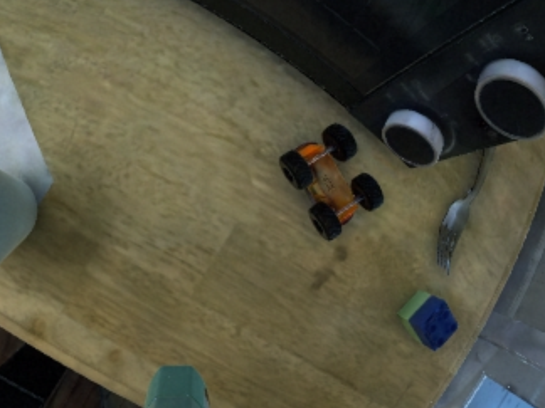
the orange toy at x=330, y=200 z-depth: 27.3 cm.
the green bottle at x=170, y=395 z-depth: 18.3 cm.
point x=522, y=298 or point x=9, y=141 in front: Point x=9, y=141.
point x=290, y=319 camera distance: 30.1 cm.
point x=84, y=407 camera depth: 106.9 cm.
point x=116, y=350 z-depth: 26.6 cm.
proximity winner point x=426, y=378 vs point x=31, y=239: Point x=31, y=239.
